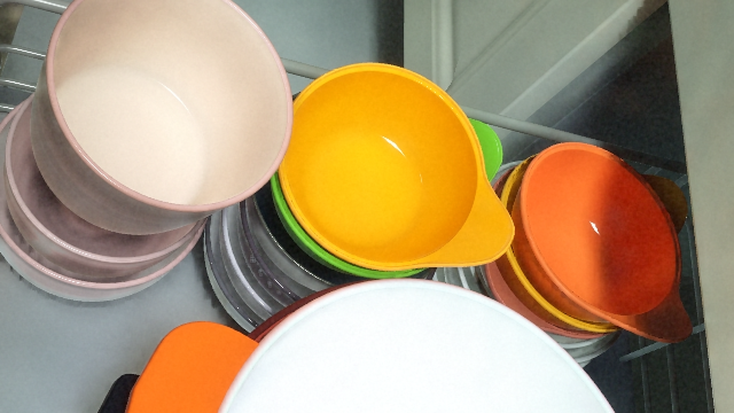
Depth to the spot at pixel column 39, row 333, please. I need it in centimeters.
61.8 cm

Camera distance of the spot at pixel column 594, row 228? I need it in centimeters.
67.0 cm

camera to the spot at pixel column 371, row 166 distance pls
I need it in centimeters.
60.3 cm

